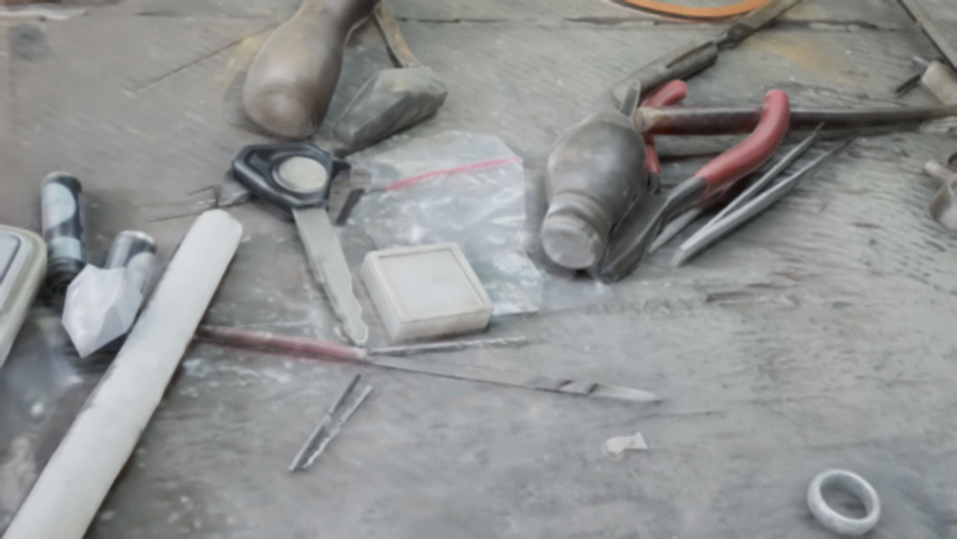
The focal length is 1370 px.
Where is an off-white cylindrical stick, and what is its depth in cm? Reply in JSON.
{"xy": [191, 285], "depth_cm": 39.1}
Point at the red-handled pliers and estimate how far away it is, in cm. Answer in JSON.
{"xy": [633, 242], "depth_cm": 44.6}
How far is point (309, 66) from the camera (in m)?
0.453
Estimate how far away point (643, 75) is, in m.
0.515
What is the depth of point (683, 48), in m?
0.538
